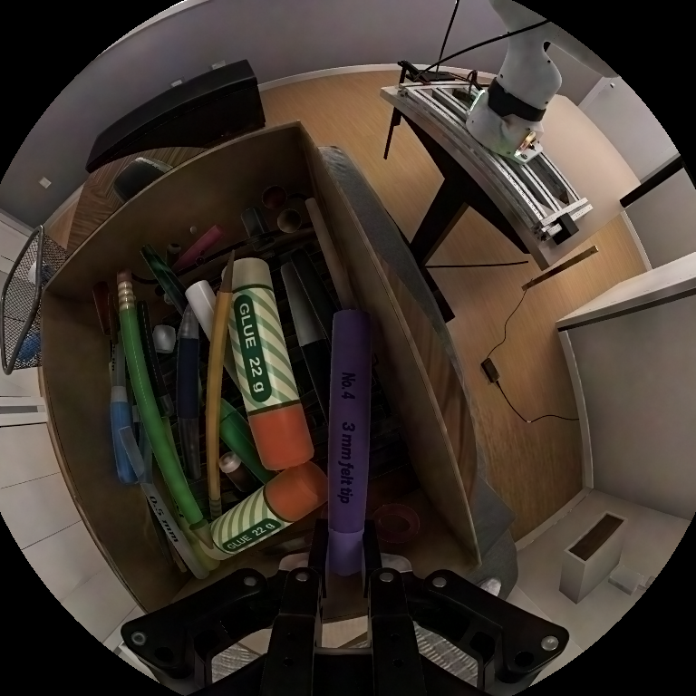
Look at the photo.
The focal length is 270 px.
The camera's distance to the green pencil at pixel x=140, y=390 comes out to 0.114 meters.
From the look of it, the yellow pencil at pixel x=212, y=393 is 0.115 meters from the camera.
In this image, the depth of the glue stick at pixel x=255, y=317 is roughly 0.115 meters.
